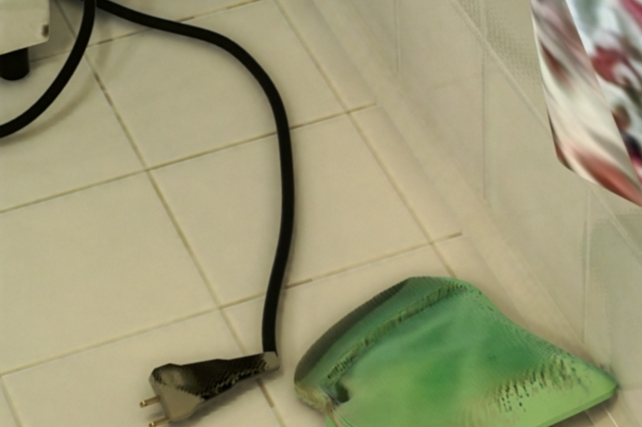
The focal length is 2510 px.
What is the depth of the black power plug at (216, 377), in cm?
119.4
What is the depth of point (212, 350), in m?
1.185
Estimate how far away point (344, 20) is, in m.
1.366
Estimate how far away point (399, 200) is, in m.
1.260
